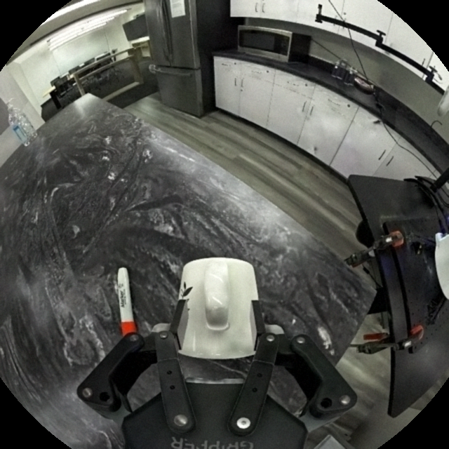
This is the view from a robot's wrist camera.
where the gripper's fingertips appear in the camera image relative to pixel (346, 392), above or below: Above
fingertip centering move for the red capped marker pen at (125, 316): Left 14 centimeters, down 8 centimeters
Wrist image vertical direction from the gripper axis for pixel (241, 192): Up
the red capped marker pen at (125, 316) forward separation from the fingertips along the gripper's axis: 6 centimeters
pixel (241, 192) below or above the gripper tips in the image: Above
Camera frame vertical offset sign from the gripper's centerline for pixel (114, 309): Down
